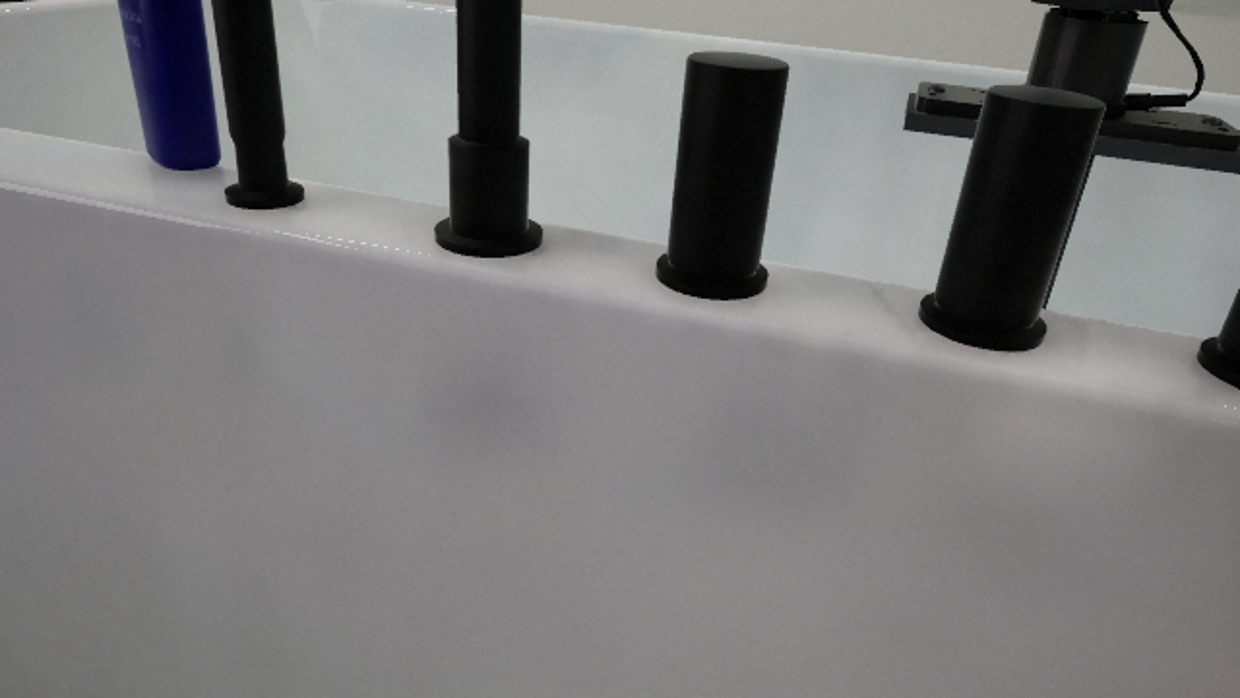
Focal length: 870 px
Can I get the width of the black tap knob near [727, 208], in cm? Reply in plain English. -> Something like 3.6 cm.
How long is the black tap knob near [727, 208] in reality, in cm? Reply in plain English. -> Around 8.9 cm long.
What's farther from the viewpoint: the black tap knob near [727, 208] or the blue bottle? Reply in plain English. -> The blue bottle is the farther one.
